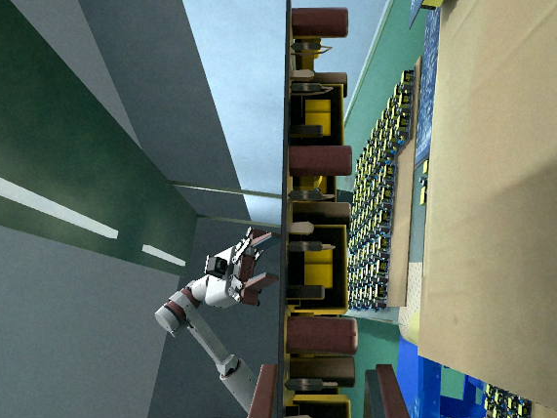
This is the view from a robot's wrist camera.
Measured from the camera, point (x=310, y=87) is twelve centimetres away.
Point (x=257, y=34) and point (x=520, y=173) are one hundred thirty centimetres apart.
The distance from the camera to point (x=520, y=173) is eighteen centimetres.
